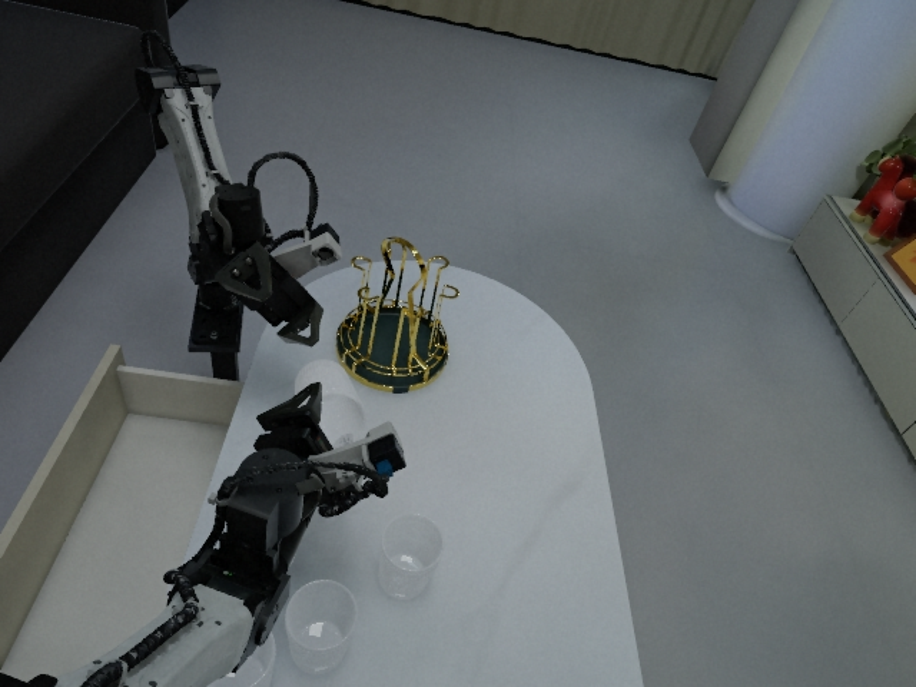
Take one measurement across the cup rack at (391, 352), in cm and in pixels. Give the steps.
Real size ≈ 25.1 cm
Edge pixels: (383, 390), (412, 244)
Size in pixels = √((412 - 383)² + (390 - 244)²) = 149 px
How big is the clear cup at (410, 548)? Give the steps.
Real size ≈ 11.4 cm
Edge pixels: (394, 597), (422, 514)
Size in pixels = √((422 - 394)² + (597 - 514)²) = 88 px
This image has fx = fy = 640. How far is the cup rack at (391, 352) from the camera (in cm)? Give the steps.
Distance from the camera = focal length × real size / size in pixels = 640 × 25.1 / 149 = 107.8 cm
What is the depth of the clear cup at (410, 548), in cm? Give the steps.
Distance from the camera = focal length × real size / size in pixels = 640 × 11.4 / 88 = 82.9 cm
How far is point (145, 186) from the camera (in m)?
1.958
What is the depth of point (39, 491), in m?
0.864
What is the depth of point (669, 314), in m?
2.004
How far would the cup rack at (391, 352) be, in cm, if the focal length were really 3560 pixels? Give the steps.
Distance from the camera = focal length × real size / size in pixels = 3560 × 25.1 / 149 = 599.7 cm
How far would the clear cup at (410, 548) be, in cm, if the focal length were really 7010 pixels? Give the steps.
Distance from the camera = focal length × real size / size in pixels = 7010 × 11.4 / 88 = 908.1 cm
